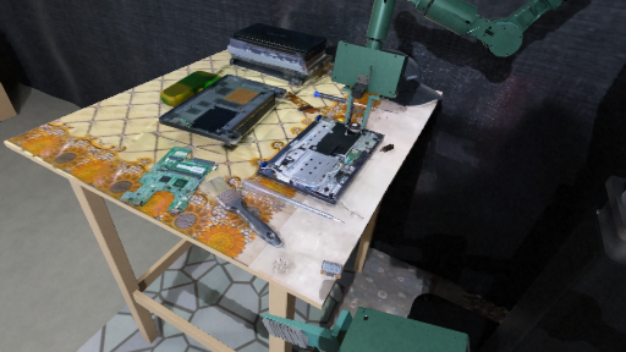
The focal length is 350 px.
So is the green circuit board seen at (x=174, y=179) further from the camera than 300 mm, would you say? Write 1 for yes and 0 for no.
1
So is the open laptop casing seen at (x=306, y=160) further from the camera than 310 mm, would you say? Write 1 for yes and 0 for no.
1
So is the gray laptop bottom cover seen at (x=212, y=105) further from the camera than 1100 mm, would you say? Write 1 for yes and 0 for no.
0
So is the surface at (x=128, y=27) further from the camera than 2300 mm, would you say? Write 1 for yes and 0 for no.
0
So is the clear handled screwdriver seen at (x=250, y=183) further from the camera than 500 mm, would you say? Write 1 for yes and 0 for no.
1
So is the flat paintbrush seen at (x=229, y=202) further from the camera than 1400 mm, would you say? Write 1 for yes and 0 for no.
0
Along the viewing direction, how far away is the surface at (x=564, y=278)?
Around 596 mm
